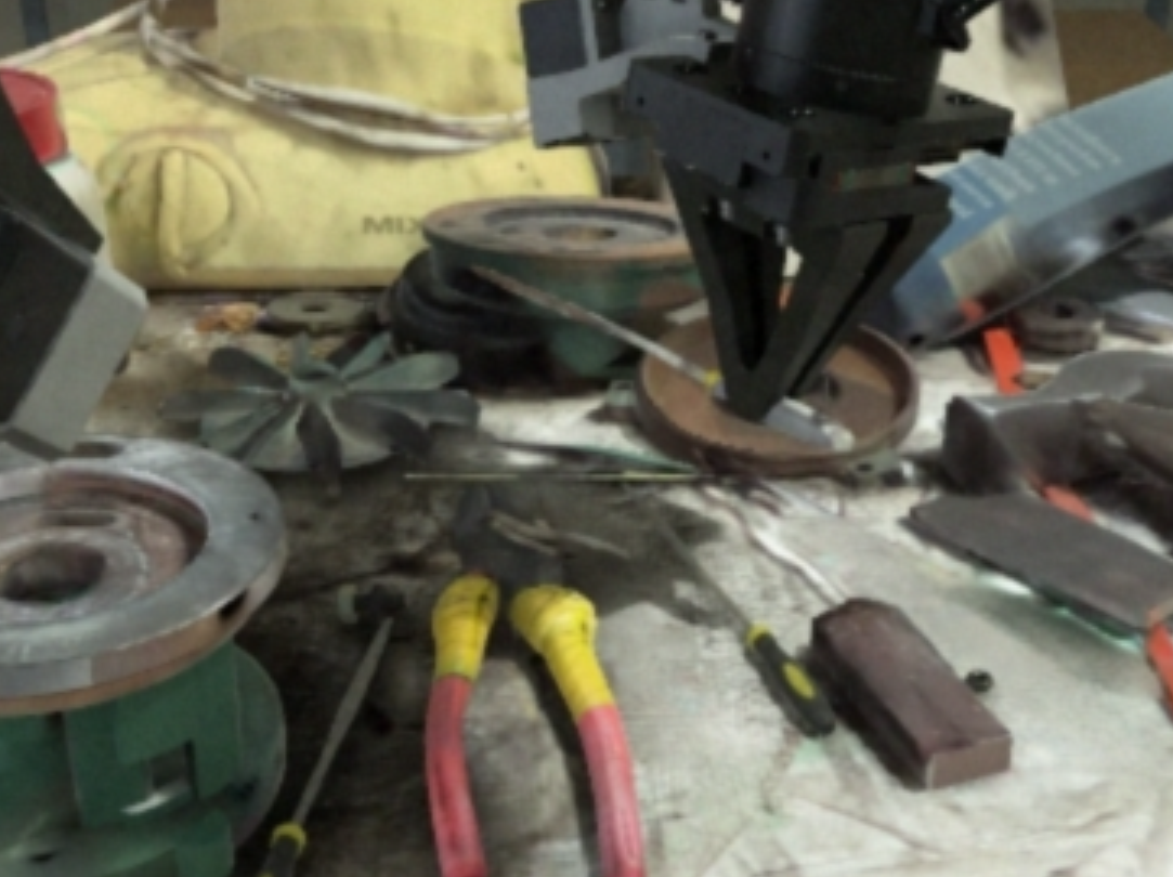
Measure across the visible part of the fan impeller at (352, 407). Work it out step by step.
Actual size ≈ 9.4 cm
Endpoints: (202, 433), (460, 390)
Size in the image = √((460 - 202)² + (433 - 390)²) = 262 px
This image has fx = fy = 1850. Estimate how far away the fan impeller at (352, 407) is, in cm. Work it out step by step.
Depth = focal length × actual size / size in the image = 1850 × 9.4 / 262 = 66.4 cm
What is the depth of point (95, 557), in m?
0.475
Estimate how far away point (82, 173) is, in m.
0.711
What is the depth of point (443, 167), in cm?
78.6
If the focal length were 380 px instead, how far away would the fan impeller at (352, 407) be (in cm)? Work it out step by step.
Depth = focal length × actual size / size in the image = 380 × 9.4 / 262 = 13.6 cm
